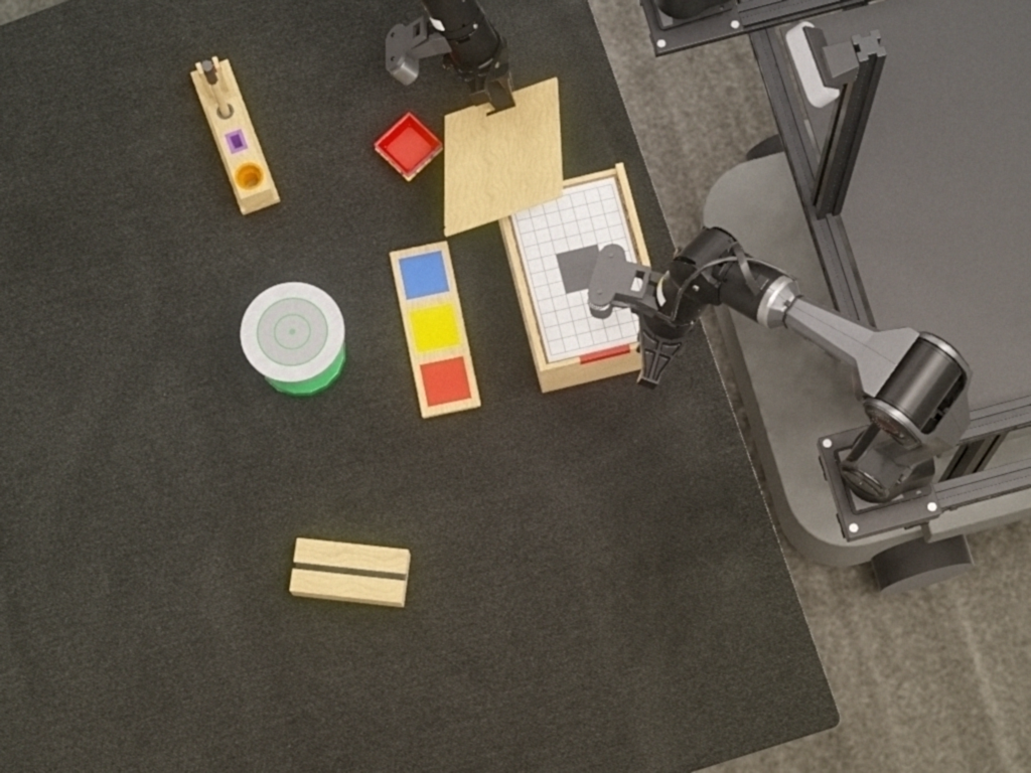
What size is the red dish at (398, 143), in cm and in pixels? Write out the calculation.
Real size ≈ 5.8 cm
Edges: (391, 161), (424, 127)
Size in the image = √((424 − 391)² + (161 − 127)²) = 47 px
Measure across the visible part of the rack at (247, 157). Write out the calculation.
Real size ≈ 4.8 cm
Edges: (215, 140), (252, 127)
Size in the image = √((252 − 215)² + (140 − 127)²) = 39 px
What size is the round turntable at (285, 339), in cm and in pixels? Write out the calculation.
Real size ≈ 12.0 cm
Edges: (240, 339), (344, 339)
Size in the image = 344 − 240 = 104 px
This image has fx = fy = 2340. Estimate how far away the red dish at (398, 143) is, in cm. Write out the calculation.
Depth = focal length × real size / size in the image = 2340 × 5.8 / 47 = 288.8 cm
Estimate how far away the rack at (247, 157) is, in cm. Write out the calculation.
Depth = focal length × real size / size in the image = 2340 × 4.8 / 39 = 288.0 cm
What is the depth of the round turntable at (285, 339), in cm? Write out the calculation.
Depth = focal length × real size / size in the image = 2340 × 12.0 / 104 = 270.0 cm
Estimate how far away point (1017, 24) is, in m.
2.908
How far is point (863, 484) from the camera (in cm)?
256.8
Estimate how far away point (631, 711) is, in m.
2.678
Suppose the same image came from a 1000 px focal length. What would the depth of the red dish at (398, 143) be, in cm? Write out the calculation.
Depth = focal length × real size / size in the image = 1000 × 5.8 / 47 = 123.4 cm
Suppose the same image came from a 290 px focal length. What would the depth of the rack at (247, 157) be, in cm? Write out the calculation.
Depth = focal length × real size / size in the image = 290 × 4.8 / 39 = 35.7 cm
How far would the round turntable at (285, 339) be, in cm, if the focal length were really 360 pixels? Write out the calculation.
Depth = focal length × real size / size in the image = 360 × 12.0 / 104 = 41.5 cm
